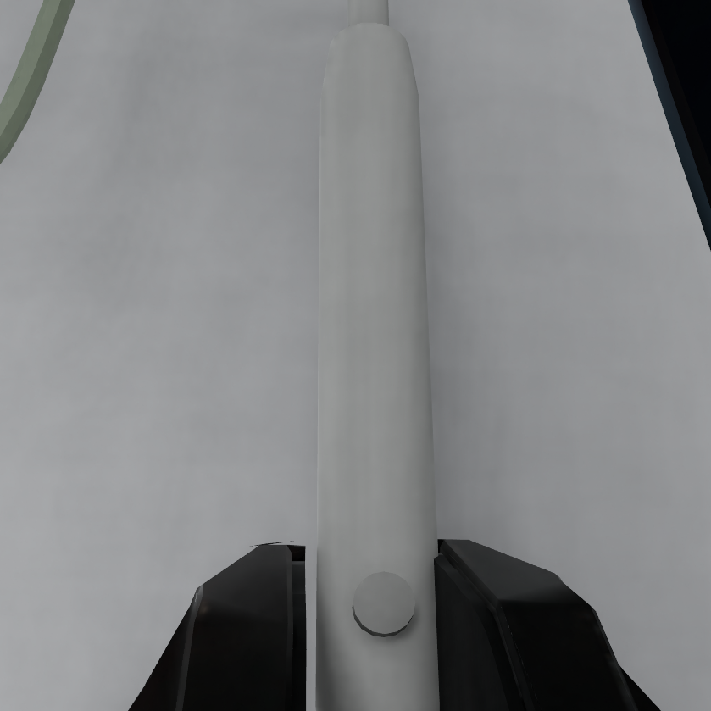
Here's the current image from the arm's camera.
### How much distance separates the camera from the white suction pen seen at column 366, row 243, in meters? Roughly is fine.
Around 0.11 meters.

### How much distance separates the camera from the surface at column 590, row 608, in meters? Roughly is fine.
Around 0.08 meters.

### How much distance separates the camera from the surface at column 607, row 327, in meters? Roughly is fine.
Around 0.17 meters.

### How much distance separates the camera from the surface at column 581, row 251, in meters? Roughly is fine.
Around 0.17 meters.

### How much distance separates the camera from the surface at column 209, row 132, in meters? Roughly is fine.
Around 0.18 meters.

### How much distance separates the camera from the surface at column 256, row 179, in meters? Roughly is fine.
Around 0.18 meters.

